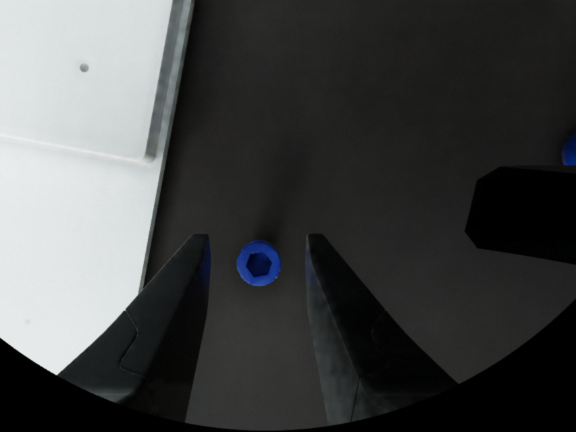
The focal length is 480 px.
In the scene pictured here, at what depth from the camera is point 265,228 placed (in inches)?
6.51

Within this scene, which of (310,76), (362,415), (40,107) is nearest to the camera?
(362,415)

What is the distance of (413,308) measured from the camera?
0.553 ft

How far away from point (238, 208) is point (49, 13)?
84 millimetres

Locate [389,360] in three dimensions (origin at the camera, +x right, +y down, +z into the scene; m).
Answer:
(0.017, 0.025, 0.083)

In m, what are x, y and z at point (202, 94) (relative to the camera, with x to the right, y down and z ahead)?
(-0.030, -0.042, 0.163)

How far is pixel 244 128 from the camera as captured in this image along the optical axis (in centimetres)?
16.4

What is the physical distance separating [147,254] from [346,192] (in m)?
0.072

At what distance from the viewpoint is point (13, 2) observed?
140 mm

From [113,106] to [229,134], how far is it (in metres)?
0.039

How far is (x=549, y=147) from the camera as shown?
0.553 feet

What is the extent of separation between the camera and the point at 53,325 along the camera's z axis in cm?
15.7

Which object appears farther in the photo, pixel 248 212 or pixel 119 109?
pixel 248 212

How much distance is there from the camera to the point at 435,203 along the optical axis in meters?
0.168

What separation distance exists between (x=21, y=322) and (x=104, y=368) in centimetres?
9.8

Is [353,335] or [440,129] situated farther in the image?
[440,129]

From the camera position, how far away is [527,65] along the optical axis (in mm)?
167
